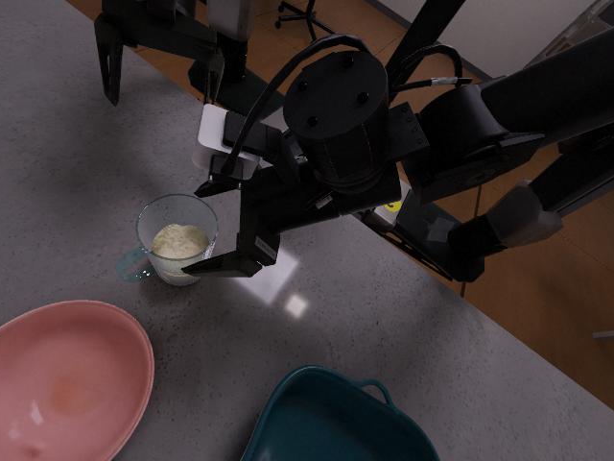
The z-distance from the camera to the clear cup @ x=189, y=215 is 31.3 centimeters.
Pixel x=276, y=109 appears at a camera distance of 59.0 centimeters.
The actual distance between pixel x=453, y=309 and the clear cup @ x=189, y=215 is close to 48.8 centimeters.
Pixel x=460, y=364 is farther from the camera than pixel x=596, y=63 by 28.1 centimeters.
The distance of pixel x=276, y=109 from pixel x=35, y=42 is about 46.7 centimeters.
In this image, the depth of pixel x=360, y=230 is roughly 50.9 centimeters.
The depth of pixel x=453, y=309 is 50.0 centimeters.
